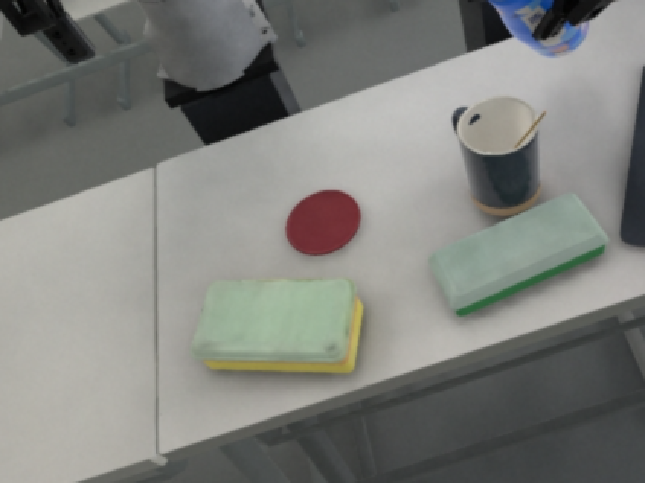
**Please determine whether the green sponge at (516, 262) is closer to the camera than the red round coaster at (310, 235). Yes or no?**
Yes

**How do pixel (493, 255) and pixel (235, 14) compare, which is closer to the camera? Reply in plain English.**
Out of pixel (493, 255) and pixel (235, 14), closest to the camera is pixel (493, 255).

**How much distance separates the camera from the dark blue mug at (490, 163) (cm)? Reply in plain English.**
The dark blue mug at (490, 163) lies at roughly 56.7 centimetres from the camera.

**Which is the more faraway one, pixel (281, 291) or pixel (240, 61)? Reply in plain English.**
In terms of distance to the camera, between pixel (281, 291) and pixel (240, 61) the larger belongs to pixel (240, 61).

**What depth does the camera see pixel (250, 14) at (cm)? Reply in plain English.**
From the lens, pixel (250, 14) is about 90.5 centimetres away.

